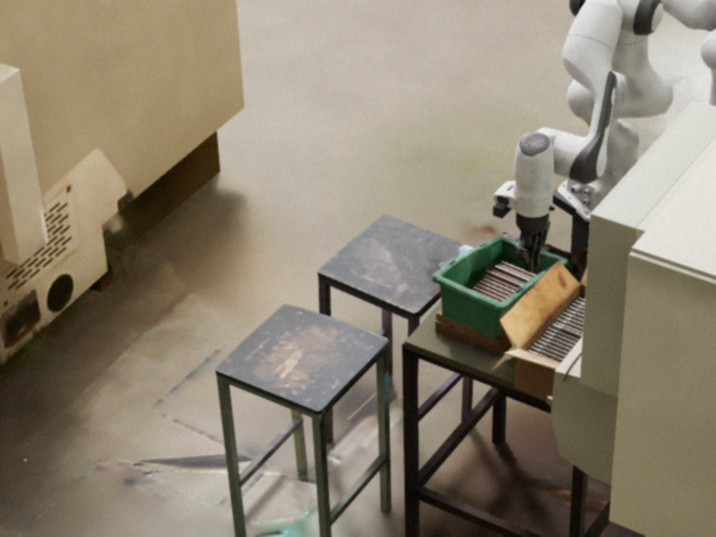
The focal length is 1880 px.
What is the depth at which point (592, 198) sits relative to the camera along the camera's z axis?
187.30 inches

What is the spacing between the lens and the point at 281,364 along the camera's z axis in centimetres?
456.1

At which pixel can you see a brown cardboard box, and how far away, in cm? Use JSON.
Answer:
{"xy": [569, 290], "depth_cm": 439.4}

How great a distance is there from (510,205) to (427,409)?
0.939m

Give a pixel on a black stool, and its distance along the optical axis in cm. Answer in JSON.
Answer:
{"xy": [327, 362], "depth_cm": 455.7}

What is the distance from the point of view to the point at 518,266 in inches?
179.95

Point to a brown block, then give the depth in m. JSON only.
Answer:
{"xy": [449, 326], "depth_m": 4.428}

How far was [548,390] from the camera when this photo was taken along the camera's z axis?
13.905ft

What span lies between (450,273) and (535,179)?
38.3 centimetres

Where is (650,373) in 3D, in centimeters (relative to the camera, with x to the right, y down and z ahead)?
(57.1, 20.5, 368.3)

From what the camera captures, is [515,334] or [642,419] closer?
[642,419]

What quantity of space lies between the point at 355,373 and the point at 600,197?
30.71 inches

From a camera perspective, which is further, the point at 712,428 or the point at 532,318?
the point at 532,318

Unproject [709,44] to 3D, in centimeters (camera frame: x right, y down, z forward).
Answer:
(88.2, -56.3, 473.6)

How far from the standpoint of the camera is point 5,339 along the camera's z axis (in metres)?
5.330

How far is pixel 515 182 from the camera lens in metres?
4.265

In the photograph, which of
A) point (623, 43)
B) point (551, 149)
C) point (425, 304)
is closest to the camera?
point (551, 149)

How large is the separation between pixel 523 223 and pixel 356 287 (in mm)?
687

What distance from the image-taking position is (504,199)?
4232 millimetres

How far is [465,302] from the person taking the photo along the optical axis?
4.358m
